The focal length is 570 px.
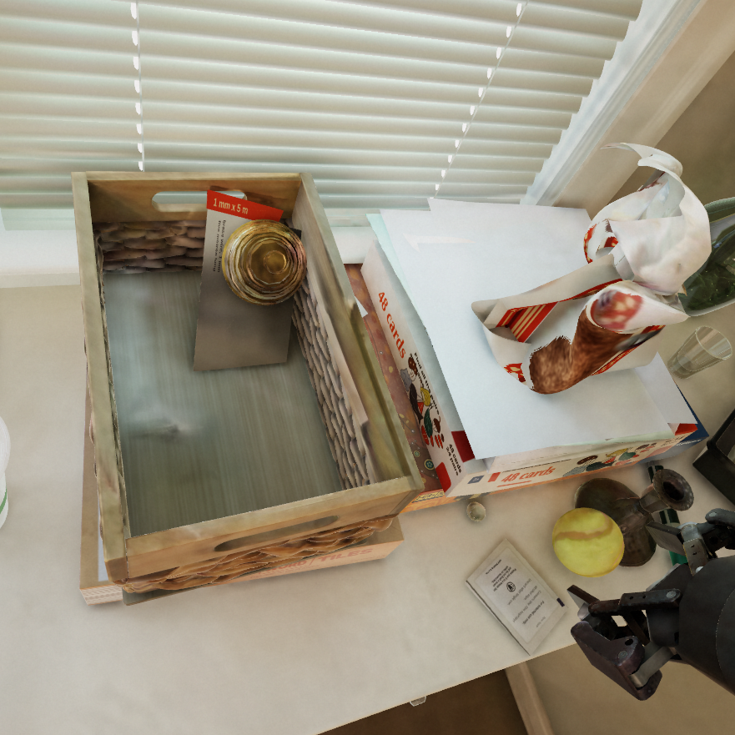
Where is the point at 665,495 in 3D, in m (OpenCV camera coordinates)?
(0.275, 0.118, 0.542)

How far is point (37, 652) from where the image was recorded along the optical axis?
414 mm

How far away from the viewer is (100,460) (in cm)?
32.0

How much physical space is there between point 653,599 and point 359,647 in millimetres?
233

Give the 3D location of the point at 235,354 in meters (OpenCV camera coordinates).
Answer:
(-0.117, -0.012, 0.504)

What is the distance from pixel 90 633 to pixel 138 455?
0.448ft

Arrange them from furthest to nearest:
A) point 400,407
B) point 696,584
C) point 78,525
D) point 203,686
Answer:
point 400,407
point 78,525
point 203,686
point 696,584

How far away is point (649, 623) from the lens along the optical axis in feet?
1.202

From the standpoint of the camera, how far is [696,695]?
1051mm

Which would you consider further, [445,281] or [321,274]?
[445,281]

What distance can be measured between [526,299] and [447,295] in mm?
86

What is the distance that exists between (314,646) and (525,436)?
24.5 cm

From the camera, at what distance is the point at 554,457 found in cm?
50.6

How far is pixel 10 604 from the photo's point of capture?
0.424 meters

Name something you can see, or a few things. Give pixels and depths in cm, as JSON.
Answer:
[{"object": "papers", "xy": [512, 430], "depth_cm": 49.2}, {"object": "crumpled printed sheet", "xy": [630, 277], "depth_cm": 43.1}, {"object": "carded pack", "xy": [260, 265], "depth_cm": 49.3}, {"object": "brown basket", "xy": [241, 432], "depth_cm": 47.6}, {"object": "white wipe packet", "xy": [526, 587], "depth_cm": 54.5}, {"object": "yellow tennis ball", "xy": [587, 528], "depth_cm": 53.5}]

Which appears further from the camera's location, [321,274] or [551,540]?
[551,540]

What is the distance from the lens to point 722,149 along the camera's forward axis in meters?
0.734

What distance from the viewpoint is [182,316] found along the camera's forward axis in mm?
521
